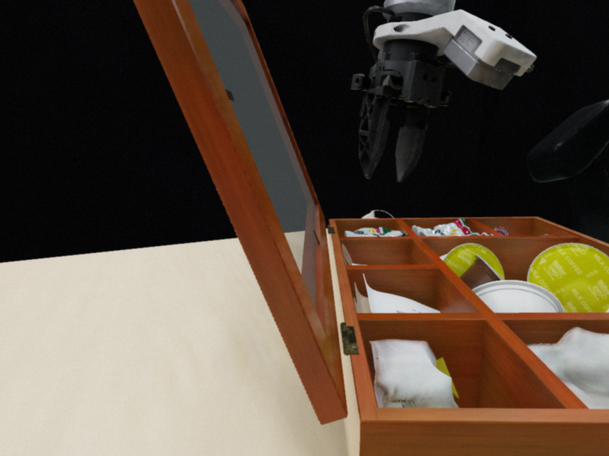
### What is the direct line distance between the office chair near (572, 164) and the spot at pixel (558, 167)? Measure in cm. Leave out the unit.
1.9

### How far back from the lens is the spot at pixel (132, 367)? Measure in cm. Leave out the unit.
22.0

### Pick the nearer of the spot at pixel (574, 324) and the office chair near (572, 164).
spot at pixel (574, 324)

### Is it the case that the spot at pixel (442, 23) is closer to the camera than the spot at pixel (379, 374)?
no

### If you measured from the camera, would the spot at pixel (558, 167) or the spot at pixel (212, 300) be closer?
spot at pixel (212, 300)

